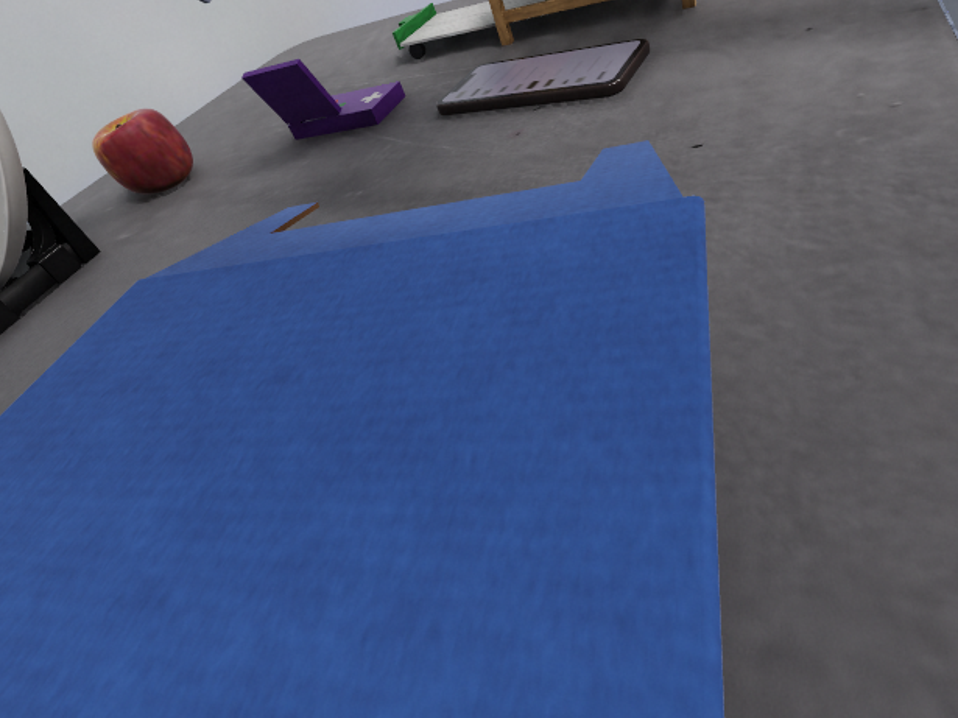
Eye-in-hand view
### Check whether the width of the red apple is under 100mm.
Yes.

### i need the depth for the red apple
Approx. 518mm.

### What is the depth value of the phone?
Approx. 406mm.

